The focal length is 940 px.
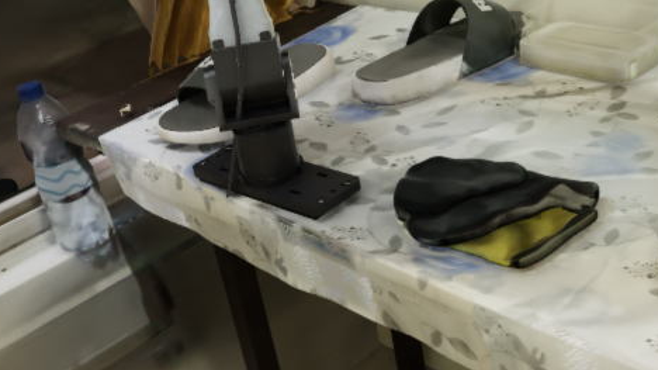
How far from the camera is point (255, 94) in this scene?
949 millimetres

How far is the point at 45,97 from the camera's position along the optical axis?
51.79 inches

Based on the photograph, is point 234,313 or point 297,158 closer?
point 297,158

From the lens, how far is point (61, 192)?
1.34m

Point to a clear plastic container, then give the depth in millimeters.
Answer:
(616,27), 1170 millimeters

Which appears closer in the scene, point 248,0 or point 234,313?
point 248,0

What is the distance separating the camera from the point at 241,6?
0.93m

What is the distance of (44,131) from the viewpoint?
4.285ft

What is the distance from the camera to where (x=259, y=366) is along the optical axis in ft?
4.94

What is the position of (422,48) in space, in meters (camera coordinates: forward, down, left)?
(1.227, -0.178, -0.122)

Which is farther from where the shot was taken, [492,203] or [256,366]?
[256,366]

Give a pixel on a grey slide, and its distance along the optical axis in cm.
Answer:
(481, 34), 117.9 cm

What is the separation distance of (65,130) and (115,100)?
8.7cm

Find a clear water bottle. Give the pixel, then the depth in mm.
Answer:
(78, 187), 1350 mm

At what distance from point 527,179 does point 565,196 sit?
0.05m

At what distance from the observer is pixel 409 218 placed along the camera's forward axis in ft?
2.87

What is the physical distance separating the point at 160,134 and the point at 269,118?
228mm

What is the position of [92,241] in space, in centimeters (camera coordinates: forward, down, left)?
(138.4, 8.2, 34.5)

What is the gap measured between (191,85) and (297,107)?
247mm

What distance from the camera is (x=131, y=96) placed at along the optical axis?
4.397 feet
